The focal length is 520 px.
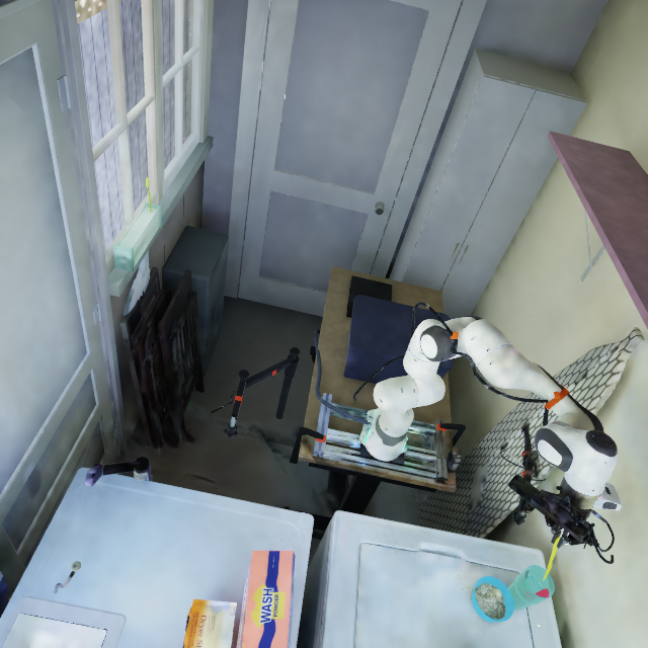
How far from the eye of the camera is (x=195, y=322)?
2.53 m

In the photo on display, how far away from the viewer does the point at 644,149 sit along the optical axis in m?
1.69

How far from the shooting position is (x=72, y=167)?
1.45m

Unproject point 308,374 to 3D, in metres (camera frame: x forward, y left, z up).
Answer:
(3.178, 0.097, -0.308)

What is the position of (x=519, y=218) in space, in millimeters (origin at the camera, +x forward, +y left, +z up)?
(2503, -949, 513)

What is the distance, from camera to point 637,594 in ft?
4.27

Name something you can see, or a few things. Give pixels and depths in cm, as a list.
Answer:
- blue bowl (487, 580): 150.9 cm
- orange detergent box (265, 624): 113.6 cm

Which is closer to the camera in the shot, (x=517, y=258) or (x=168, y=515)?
(x=168, y=515)

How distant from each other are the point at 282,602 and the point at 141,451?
5.454 ft

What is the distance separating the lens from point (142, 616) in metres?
1.31

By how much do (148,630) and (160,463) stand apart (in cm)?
134.8

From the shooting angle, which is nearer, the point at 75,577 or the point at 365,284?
the point at 75,577

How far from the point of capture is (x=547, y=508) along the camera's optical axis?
3.966 ft

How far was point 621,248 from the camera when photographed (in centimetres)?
124.2

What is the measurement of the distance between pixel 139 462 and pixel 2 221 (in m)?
0.75

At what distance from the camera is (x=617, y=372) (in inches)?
59.83

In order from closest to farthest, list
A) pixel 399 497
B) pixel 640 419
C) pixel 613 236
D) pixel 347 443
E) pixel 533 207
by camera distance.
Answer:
pixel 613 236, pixel 640 419, pixel 347 443, pixel 533 207, pixel 399 497

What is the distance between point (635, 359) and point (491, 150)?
3.898ft
